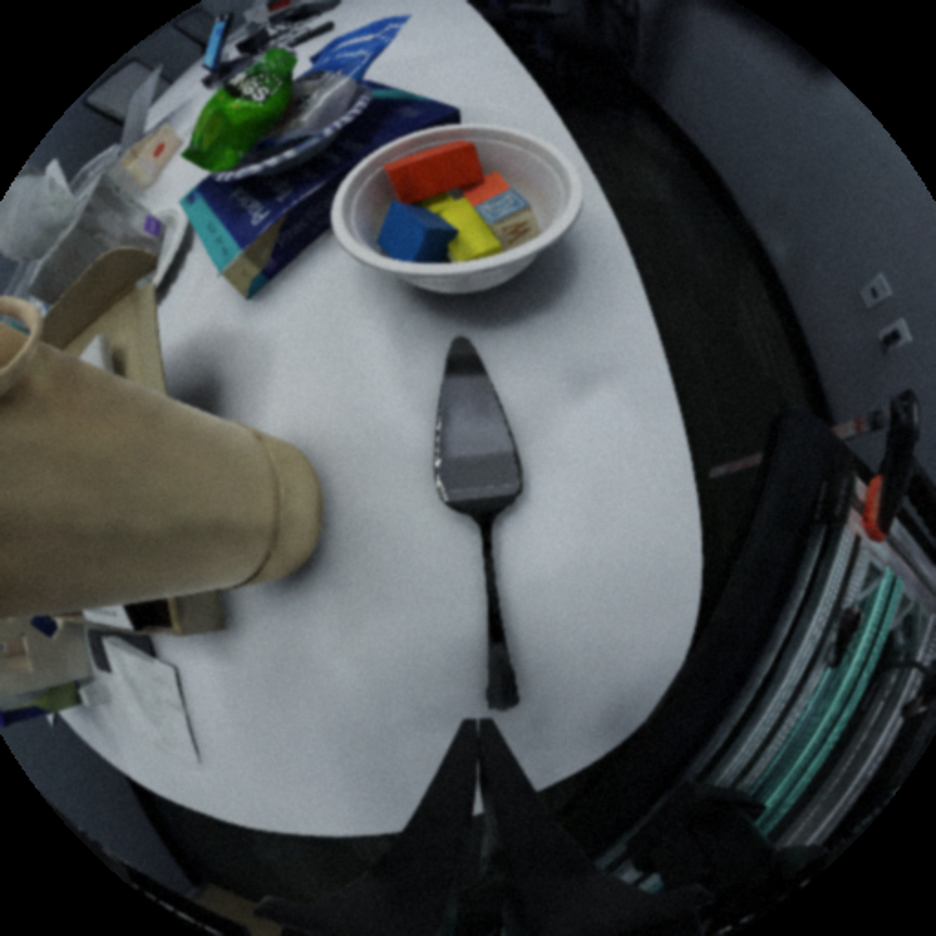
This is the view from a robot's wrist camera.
the white flat sheet at <152, 699> offset from the gripper tips along pointing direction ... 7.2 cm
point <567, 152> height off gripper centerline, wrist view ... up 32.0 cm
alignment offset from the gripper axis to the metal cake server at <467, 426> ... left 0.3 cm / up 7.1 cm
